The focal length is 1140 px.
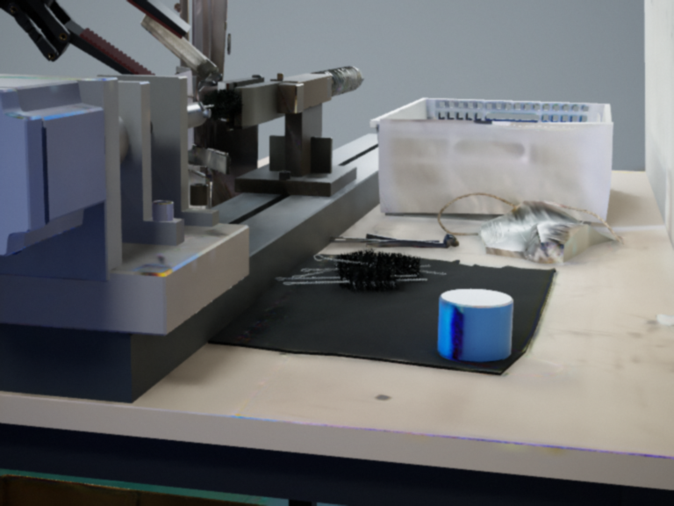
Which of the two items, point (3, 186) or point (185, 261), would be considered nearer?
point (3, 186)

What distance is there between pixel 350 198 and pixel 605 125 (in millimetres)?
284

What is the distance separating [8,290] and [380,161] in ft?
2.199

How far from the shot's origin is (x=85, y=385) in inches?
26.47

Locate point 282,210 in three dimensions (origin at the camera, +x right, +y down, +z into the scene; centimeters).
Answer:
(-5.2, -4.0, 108.7)

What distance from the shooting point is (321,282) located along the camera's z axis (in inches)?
36.79

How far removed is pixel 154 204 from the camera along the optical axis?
0.719m

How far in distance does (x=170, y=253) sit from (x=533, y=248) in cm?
47.2

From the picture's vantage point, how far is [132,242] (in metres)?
0.725

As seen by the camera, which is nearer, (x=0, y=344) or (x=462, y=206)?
(x=0, y=344)

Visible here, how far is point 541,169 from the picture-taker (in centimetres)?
124.6

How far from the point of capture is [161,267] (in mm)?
657

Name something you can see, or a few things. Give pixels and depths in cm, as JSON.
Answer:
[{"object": "short blue cylinder", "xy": [485, 328], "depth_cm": 74.4}, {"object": "finished brush", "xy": [377, 283], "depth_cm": 93.8}, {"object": "white plastic crate", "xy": [412, 171], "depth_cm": 127.3}]

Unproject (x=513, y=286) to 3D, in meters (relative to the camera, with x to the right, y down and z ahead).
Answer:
(0.149, 0.029, 0.965)

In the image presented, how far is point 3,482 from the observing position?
158.2cm

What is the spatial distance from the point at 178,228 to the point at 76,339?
0.099 meters

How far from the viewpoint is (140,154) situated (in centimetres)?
71.2

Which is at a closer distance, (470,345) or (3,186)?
(3,186)
